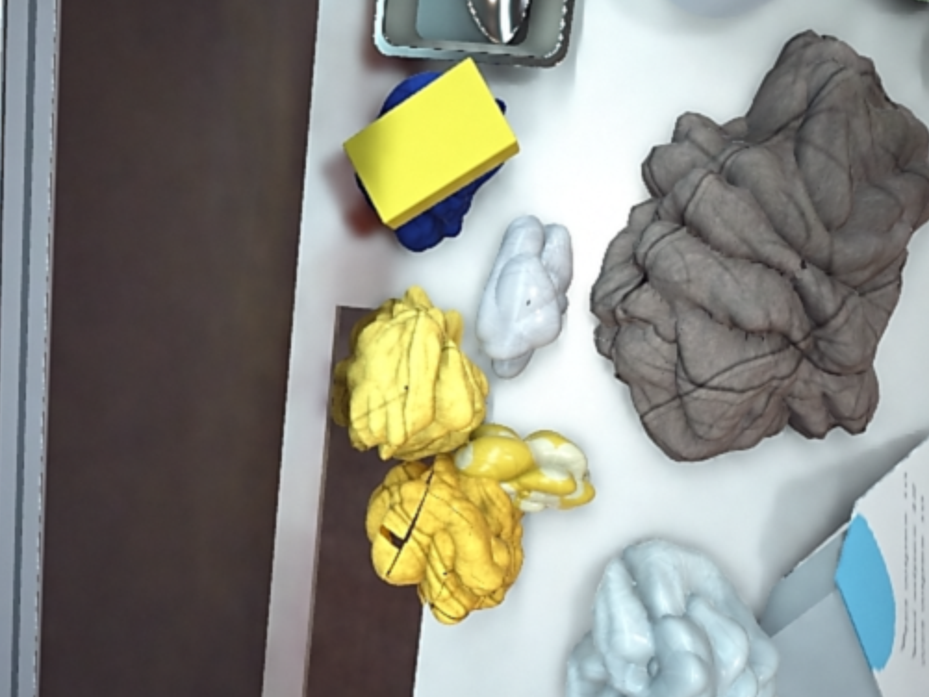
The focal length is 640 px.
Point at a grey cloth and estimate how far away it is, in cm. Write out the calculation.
Location: (738, 364)
Opposite edges: (695, 461), (838, 41)
Size in the image = √((838 − 695)² + (461 − 41)²) = 444 px
Actual size ≈ 30.7 cm
Distance = focal length × actual size / size in the image = 640 × 30.7 / 444 = 44.3 cm
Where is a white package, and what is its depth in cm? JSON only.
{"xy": [890, 655], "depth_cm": 45.9}
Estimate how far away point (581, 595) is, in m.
0.539
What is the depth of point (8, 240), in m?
0.196
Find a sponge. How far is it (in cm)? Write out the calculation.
Location: (416, 164)
Opposite edges: (363, 185), (496, 103)
Size in the image = √((496 − 363)² + (185 − 103)²) = 156 px
Actual size ≈ 10.0 cm
Distance = focal length × actual size / size in the image = 640 × 10.0 / 156 = 41.0 cm
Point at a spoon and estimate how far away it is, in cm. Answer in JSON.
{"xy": [507, 8], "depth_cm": 48.5}
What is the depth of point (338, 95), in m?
0.510
